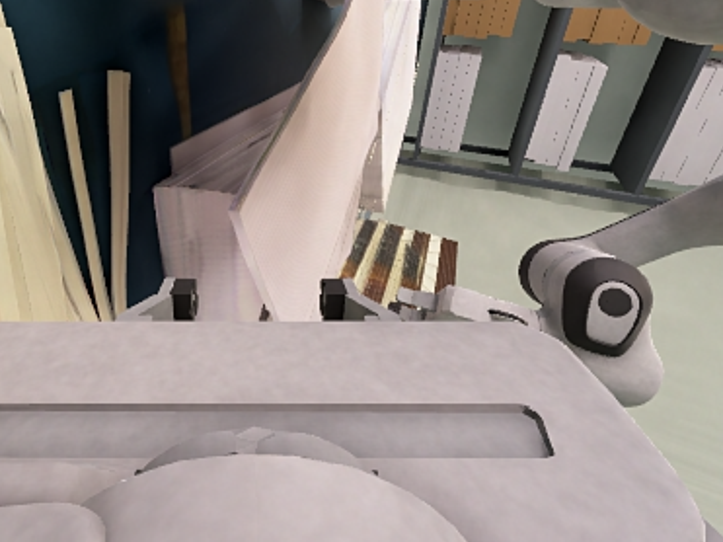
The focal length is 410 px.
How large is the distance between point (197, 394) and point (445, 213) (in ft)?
6.762

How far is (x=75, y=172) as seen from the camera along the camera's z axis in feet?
0.756

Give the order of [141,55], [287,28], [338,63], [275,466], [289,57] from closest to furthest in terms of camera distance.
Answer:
[275,466]
[141,55]
[338,63]
[287,28]
[289,57]

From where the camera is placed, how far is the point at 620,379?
0.581 meters

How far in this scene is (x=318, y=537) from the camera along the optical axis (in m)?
0.062

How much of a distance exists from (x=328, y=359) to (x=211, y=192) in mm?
251

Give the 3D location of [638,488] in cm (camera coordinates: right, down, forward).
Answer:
(5.3, 4.2, 11.3)

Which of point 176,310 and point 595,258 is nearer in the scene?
point 176,310

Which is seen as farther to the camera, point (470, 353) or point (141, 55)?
point (141, 55)

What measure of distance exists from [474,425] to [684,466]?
1.356m

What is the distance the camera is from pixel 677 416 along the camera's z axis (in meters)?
1.368

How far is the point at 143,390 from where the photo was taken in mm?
107

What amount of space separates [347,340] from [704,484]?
1.357m

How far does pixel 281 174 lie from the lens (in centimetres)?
27.6

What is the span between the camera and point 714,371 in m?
1.531

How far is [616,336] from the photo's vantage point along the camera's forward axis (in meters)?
0.558

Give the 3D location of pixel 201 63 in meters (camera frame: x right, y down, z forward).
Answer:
(-0.164, -0.211, 0.355)
